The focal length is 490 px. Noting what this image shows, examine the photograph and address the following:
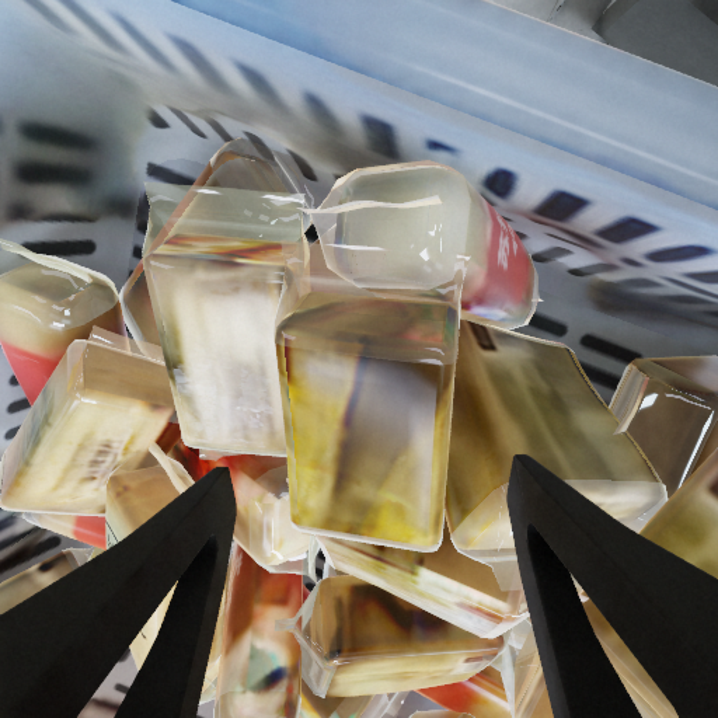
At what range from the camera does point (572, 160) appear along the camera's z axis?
0.09m

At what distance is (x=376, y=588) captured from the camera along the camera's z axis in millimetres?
190

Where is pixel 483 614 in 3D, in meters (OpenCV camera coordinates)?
(0.035, 0.073, 0.141)

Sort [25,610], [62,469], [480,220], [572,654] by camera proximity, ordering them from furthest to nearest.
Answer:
[62,469] → [480,220] → [572,654] → [25,610]

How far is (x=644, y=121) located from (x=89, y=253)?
20.8 cm

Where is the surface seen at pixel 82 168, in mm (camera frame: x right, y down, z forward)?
(-107, -73, 191)

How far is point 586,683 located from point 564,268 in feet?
0.45

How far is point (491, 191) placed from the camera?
0.12 m

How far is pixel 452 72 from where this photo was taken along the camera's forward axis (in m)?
0.08

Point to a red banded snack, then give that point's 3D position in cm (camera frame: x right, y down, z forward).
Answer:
(439,219), at (1.7, -2.9, 10.4)

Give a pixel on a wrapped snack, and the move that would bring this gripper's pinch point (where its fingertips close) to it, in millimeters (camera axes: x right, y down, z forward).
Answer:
(356, 398), offset (-3, -18, 6)

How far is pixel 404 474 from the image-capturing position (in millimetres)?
127

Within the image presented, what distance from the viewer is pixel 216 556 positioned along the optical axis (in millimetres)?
103

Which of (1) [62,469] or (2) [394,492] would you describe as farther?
(1) [62,469]

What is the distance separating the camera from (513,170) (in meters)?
0.10

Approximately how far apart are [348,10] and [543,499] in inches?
3.57

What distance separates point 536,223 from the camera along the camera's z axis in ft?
0.45
